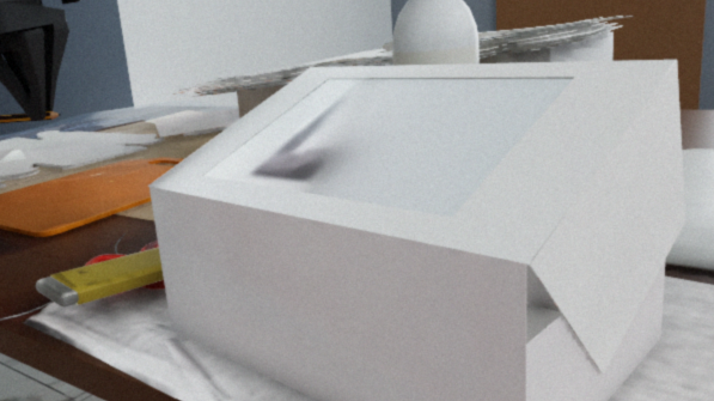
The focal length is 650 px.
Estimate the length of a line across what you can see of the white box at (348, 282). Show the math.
Physical size: about 20.2 cm
Edges: (165, 287), (664, 276)
Apparent size = sqrt((664 - 165)^2 + (287 - 276)^2) = 499 px
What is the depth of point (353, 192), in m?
0.229
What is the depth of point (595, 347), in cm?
20.8
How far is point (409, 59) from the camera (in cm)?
40.3
